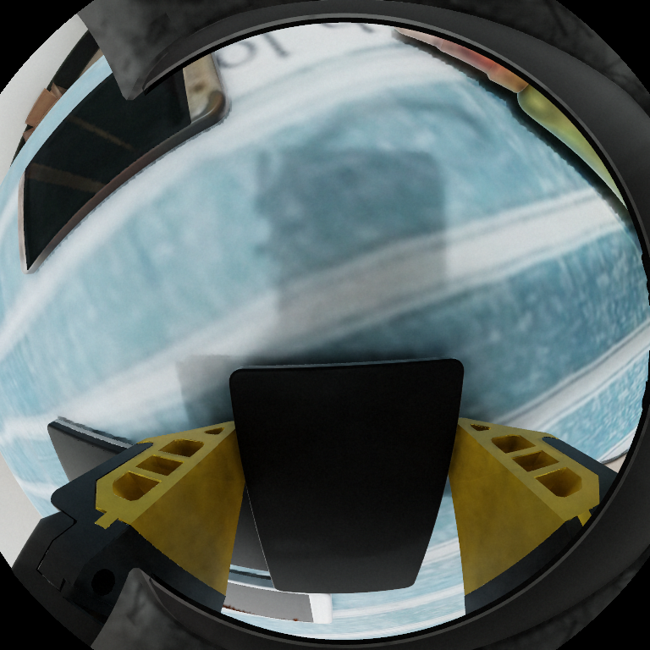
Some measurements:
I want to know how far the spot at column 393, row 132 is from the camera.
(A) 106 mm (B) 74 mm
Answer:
B
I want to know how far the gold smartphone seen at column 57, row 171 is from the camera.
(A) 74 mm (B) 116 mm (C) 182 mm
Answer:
A
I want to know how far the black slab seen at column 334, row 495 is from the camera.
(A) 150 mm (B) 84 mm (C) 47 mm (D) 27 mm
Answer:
B
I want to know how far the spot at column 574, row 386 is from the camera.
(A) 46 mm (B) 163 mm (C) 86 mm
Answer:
C
